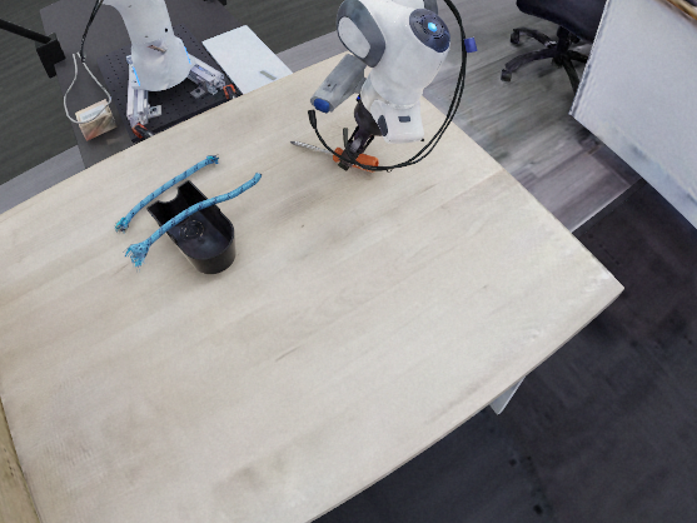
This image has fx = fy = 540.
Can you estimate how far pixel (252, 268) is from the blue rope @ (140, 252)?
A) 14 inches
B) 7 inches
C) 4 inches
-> B
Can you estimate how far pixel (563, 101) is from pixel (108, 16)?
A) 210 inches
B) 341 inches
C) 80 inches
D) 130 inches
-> C
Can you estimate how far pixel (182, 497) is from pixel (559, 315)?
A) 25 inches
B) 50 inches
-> A
